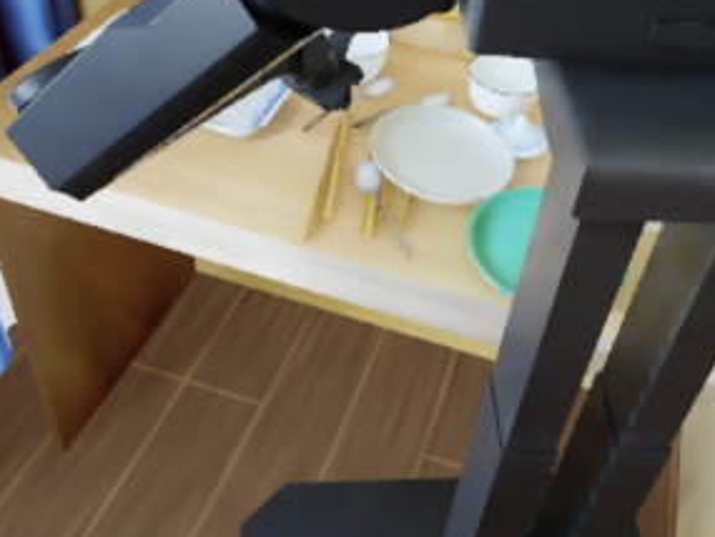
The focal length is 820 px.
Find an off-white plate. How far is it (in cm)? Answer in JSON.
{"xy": [430, 166], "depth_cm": 107.8}
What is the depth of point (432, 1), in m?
0.49
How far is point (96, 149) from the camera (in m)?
0.64
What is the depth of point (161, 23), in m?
0.54
